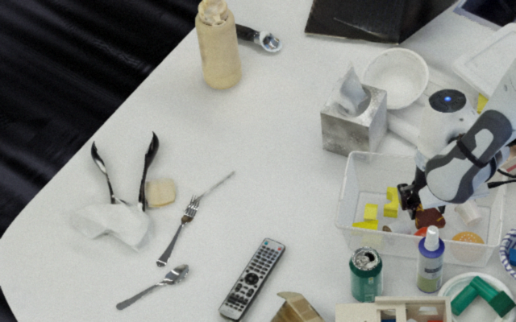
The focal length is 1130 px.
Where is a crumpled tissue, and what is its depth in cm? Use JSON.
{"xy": [122, 219], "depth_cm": 240.0}
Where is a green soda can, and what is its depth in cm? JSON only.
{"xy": [364, 291], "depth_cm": 222.8}
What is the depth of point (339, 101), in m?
2.372
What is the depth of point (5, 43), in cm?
385.7
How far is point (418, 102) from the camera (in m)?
2.555
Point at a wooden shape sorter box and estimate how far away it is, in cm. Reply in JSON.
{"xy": [342, 311], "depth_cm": 211.5}
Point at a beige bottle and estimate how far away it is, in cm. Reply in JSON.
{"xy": [222, 62], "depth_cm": 257.6}
